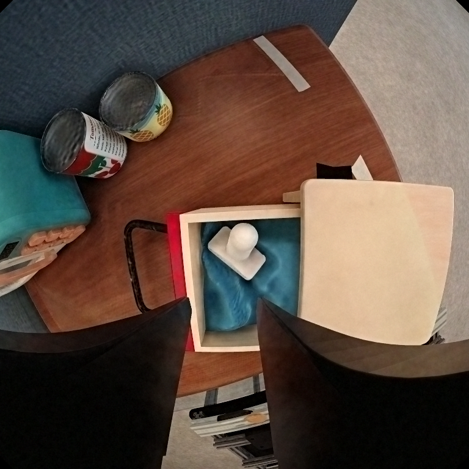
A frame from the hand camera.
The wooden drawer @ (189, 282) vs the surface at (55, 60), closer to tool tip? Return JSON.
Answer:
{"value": "wooden drawer @ (189, 282)"}
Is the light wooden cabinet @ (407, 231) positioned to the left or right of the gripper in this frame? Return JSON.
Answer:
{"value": "right"}
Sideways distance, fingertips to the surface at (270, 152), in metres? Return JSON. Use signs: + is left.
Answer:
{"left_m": -0.043}
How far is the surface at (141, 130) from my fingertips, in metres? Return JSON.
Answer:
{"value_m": 0.178}
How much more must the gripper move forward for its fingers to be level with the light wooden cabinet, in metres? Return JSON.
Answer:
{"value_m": 0.042}
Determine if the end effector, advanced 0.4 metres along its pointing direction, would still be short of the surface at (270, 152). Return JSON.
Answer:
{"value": false}
